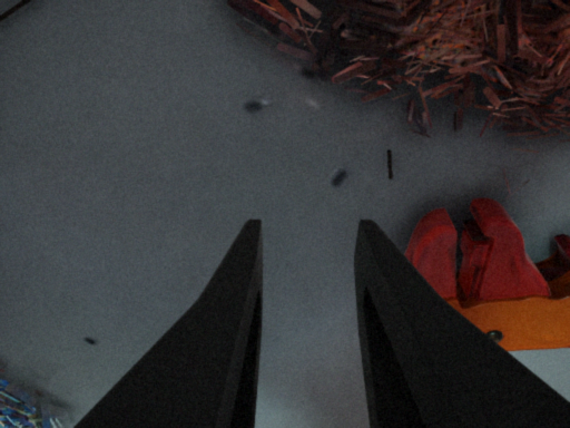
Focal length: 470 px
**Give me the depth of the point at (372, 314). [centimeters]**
Depth: 9.8 centimeters.

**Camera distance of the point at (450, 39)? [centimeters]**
Its depth is about 12.9 centimeters.

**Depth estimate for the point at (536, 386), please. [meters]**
Depth: 0.056 meters.

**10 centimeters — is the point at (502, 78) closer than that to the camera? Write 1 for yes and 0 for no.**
0

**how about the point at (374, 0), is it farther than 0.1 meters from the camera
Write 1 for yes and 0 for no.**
1

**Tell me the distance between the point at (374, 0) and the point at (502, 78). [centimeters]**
Roughly 4.9 centimeters.

